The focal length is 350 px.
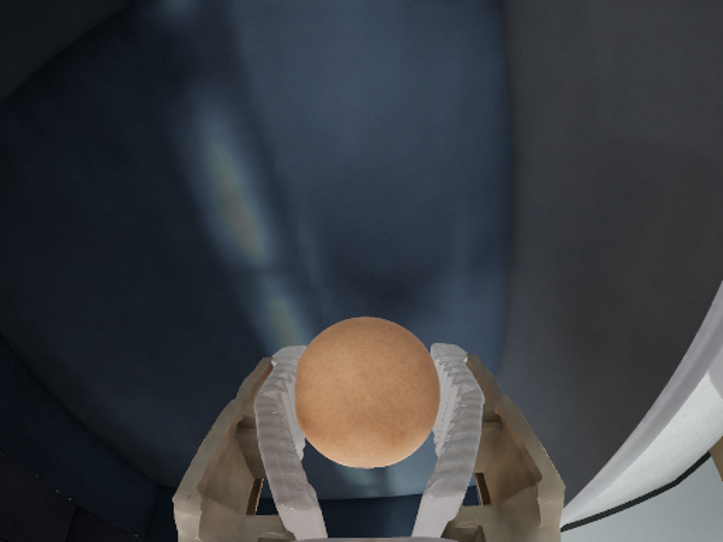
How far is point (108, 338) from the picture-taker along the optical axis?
22.0 centimetres

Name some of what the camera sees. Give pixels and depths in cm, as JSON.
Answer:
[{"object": "round fruit", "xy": [367, 419], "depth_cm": 10.0}]

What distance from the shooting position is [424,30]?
11.4 cm

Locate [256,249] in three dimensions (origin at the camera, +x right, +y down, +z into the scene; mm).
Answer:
(-54, -11, 174)

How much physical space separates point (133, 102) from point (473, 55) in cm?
15.2

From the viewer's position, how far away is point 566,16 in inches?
2.63

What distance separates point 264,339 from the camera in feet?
0.698

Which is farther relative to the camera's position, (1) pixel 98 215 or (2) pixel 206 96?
(1) pixel 98 215

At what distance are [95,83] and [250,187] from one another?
0.099m

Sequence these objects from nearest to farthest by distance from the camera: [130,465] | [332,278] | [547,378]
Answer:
[547,378] < [332,278] < [130,465]

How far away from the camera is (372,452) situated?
10.2 centimetres

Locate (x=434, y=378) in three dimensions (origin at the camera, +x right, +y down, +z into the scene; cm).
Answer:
(2.5, 3.7, 11.5)

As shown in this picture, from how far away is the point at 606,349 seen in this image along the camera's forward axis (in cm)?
8.5

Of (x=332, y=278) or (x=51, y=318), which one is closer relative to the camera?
(x=332, y=278)

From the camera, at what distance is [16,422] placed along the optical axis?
225 mm

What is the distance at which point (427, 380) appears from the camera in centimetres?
11.0

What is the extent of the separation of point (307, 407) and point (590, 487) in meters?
0.111

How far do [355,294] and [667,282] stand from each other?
0.499 ft
